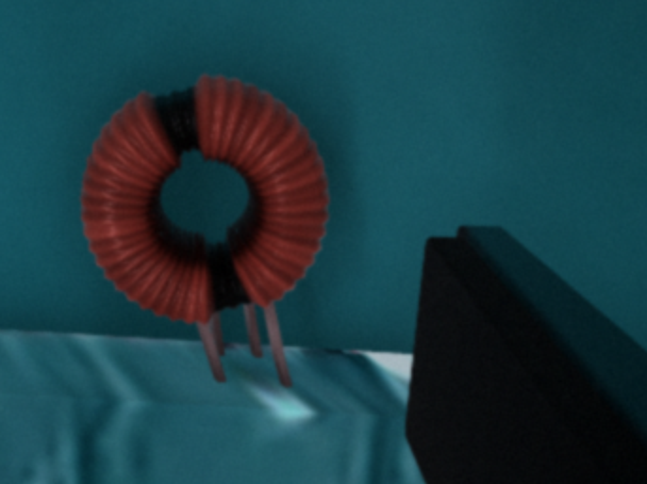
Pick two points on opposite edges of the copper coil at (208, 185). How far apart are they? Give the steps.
Real size ≈ 2.7 cm
Endpoints: (178, 319), (233, 77)
Size in pixels = √((233 - 178)² + (319 - 77)²) = 248 px
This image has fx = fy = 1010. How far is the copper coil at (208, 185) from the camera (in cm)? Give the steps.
Depth = focal length × real size / size in pixels = 1010 × 2.7 / 248 = 11.0 cm
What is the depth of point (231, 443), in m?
0.113
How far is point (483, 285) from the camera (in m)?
0.073
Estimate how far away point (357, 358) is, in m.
0.123
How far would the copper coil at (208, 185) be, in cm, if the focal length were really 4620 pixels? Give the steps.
Depth = focal length × real size / size in pixels = 4620 × 2.7 / 248 = 50.3 cm
